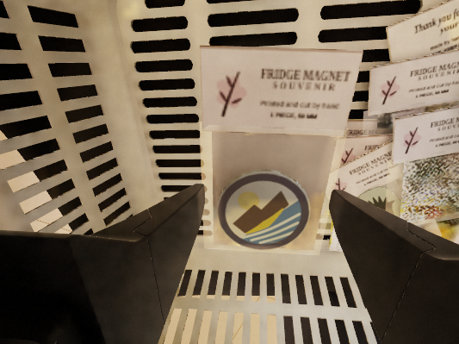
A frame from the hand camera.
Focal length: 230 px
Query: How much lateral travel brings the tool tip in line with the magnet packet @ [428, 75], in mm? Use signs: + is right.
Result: 106
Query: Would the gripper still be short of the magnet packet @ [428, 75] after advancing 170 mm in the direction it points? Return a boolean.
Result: false
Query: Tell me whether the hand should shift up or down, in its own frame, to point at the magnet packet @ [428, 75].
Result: up
